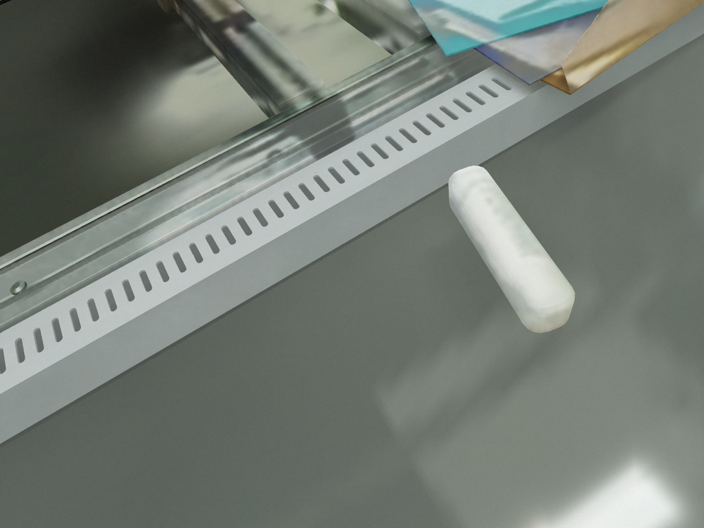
Tell me if the white rounded bar at (x=520, y=273) is farther away than the brown envelope at (x=620, y=21). Answer yes or no. Answer: No.
Tell me if the spot at pixel (x=402, y=58) is farther away than the spot at pixel (x=557, y=269). Answer yes or no. Answer: Yes.
Tell me if the spot at pixel (x=508, y=290) is farther away than the spot at pixel (x=557, y=3). Answer yes or no. Answer: No.
Tell me if the spot at pixel (x=463, y=180) is farther away than the spot at pixel (x=583, y=39). Answer yes or no. Answer: No.
What is the distance between the camera and the spot at pixel (x=551, y=27) (cm)? Tell me briefly. Answer: 36 cm from the camera.
how far away is the brown envelope at (x=620, y=21) from the white rounded bar at (x=520, y=273)
Give it in cm. Tell me briefly. Answer: About 21 cm, straight-line.
Can you measure the spot at pixel (x=583, y=39) to the spot at pixel (x=402, y=58) (cm)? Tell me briefly. Answer: About 13 cm, straight-line.
